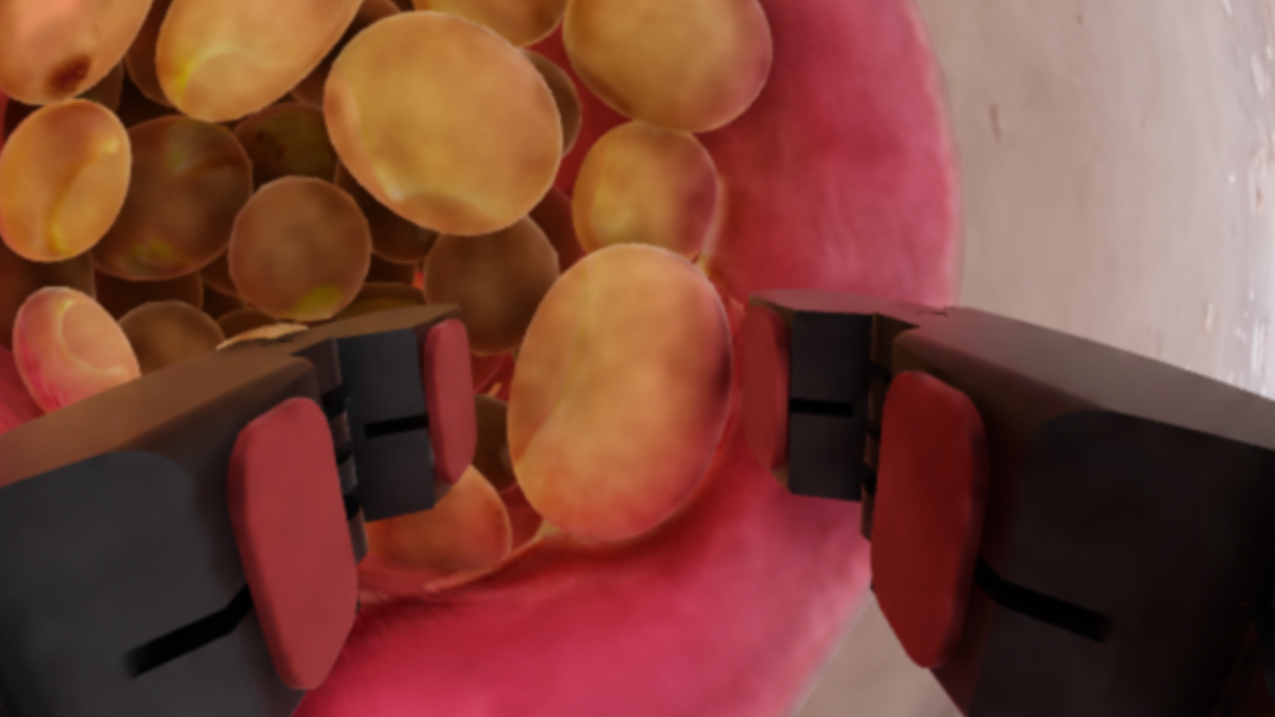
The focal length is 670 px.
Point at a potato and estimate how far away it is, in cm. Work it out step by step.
Pixel: (593, 407)
Opposite edges: (584, 539), (656, 248)
Apparent span = sqrt((656 - 584)^2 + (539 - 248)^2) = 300 px
True span: about 8.1 cm
Distance = focal length * true span / apparent span = 670 * 8.1 / 300 = 18.1 cm
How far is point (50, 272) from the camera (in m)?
0.143
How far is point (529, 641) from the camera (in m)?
0.133
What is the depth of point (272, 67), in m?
0.136
